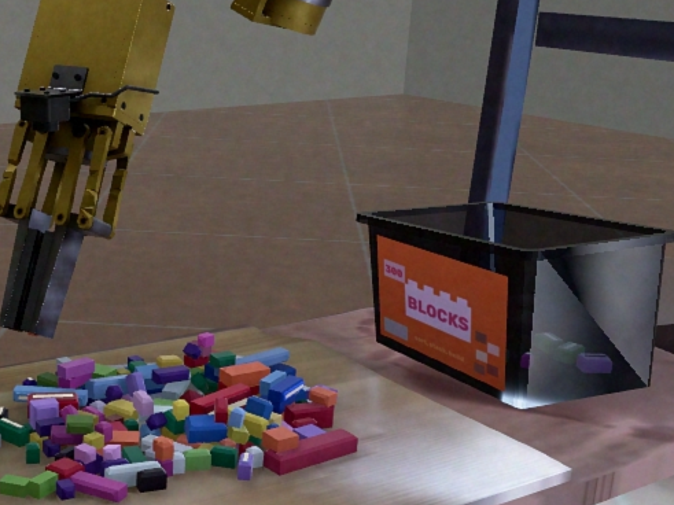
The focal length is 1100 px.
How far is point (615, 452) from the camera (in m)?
0.76
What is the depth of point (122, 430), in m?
0.70
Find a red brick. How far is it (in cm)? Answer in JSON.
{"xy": [315, 450], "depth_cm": 68.5}
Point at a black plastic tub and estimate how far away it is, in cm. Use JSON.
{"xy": [482, 287], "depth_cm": 82.1}
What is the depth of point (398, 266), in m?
0.90
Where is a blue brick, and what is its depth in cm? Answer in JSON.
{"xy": [199, 431], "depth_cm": 68.6}
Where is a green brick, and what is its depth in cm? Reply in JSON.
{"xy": [13, 430], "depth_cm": 68.7}
